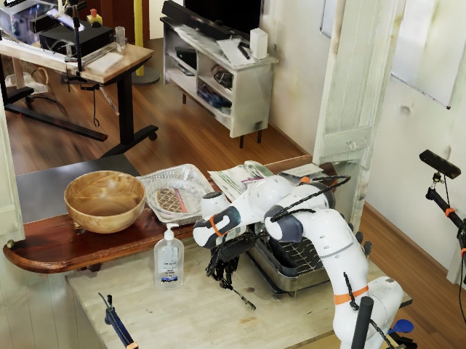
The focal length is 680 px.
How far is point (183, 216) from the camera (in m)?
2.426
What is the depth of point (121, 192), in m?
2.480
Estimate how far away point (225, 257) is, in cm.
222.1
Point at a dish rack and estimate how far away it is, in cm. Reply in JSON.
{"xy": [311, 278], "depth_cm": 237.3}
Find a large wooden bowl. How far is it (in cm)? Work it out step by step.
Location: (113, 212)
Edge pixels: (64, 202), (145, 202)
Apparent size = 145 - 64 = 81 px
Physical size ≈ 26.6 cm
Distance from the camera = focal length * physical size / apparent size = 680 * 26.6 / 81 = 223.3 cm
